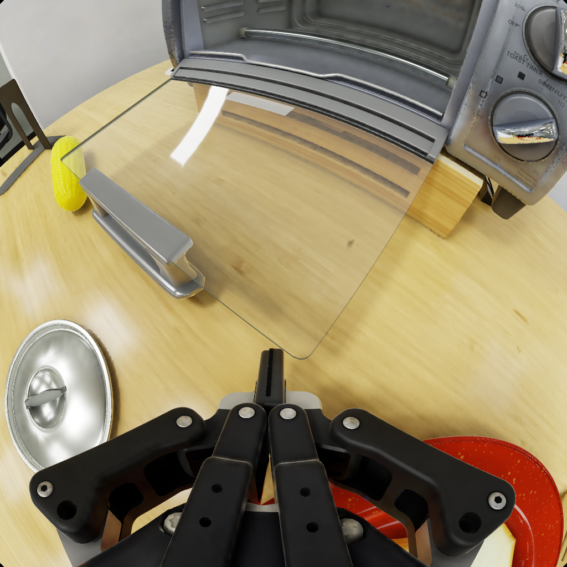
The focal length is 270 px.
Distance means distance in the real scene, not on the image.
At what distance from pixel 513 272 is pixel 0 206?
64.0cm

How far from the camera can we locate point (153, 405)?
14.1 centimetres

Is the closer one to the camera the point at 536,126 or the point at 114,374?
the point at 536,126

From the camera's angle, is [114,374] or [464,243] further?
[464,243]

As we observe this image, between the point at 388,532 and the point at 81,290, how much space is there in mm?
268

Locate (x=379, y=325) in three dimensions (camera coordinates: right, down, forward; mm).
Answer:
(60, 27, 164)

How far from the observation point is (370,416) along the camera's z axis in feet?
0.24

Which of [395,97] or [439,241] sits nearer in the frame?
[395,97]

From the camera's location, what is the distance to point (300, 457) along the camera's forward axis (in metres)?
0.06

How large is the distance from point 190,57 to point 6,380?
0.36m

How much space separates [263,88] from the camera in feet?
0.61

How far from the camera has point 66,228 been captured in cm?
20.9

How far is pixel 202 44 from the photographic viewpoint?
0.22 meters

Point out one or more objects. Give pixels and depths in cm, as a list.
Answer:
- silver pot lid (42, 403): 12.9 cm
- black bookend (46, 142): 28.0 cm

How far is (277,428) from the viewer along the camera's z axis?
7.0 centimetres

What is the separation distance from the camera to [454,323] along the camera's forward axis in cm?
16.4

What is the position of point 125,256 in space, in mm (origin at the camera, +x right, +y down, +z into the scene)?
(-124, -22, 191)

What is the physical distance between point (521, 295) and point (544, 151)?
13.0 centimetres
